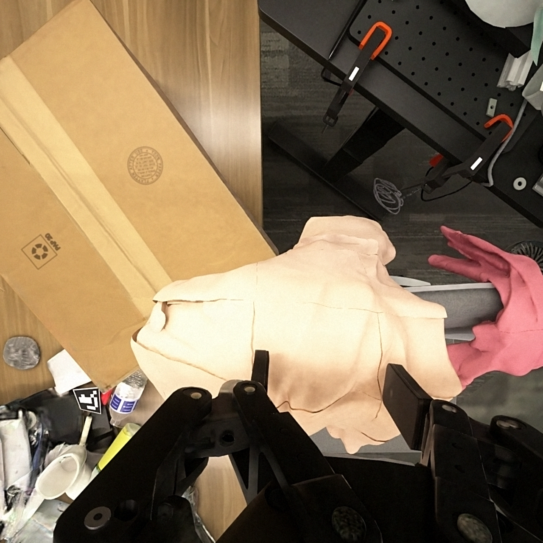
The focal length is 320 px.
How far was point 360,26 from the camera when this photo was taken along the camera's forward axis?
18.26 inches

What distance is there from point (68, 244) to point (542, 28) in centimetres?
69.6

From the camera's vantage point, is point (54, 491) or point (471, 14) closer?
point (471, 14)

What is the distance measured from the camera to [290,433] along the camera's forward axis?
3.28 inches

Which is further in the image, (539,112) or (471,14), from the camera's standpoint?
(539,112)

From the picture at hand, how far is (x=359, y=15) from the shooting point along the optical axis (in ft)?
1.51

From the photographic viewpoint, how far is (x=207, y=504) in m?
0.82

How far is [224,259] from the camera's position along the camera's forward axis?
0.47 meters

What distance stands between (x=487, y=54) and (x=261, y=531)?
63.9 cm

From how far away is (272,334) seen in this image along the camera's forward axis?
0.17m

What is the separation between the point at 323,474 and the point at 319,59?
566mm

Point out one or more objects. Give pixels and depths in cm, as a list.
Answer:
- crumpled plastic bag [29,507]: 75.2 cm
- white cup [58,477]: 74.6 cm
- grey disc [15,352]: 75.5 cm

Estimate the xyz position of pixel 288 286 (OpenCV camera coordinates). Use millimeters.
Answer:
(10, 9, 184)

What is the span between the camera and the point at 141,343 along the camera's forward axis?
0.668ft

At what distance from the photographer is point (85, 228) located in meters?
0.47

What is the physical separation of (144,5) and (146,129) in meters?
0.42

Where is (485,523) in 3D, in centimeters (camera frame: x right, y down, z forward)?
(4.5, 5.3, 6.6)
